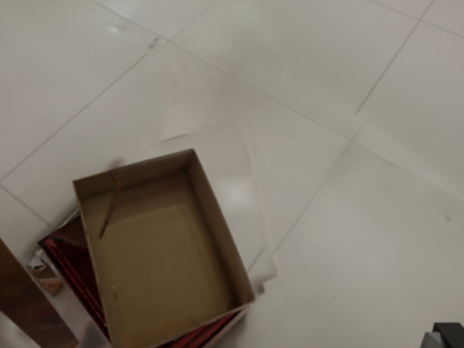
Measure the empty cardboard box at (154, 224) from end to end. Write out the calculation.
Real size ≈ 32.7 cm
Endpoints: (137, 162), (186, 333)
Size in pixels = √((186 − 137)² + (333 − 162)²) = 178 px
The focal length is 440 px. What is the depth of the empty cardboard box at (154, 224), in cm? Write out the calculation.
Depth = focal length × real size / size in pixels = 440 × 32.7 / 178 = 80.8 cm
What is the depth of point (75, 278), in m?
0.938
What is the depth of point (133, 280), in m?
0.812
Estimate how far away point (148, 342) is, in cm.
75.9
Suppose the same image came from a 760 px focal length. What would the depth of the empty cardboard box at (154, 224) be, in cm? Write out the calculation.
Depth = focal length × real size / size in pixels = 760 × 32.7 / 178 = 139.6 cm
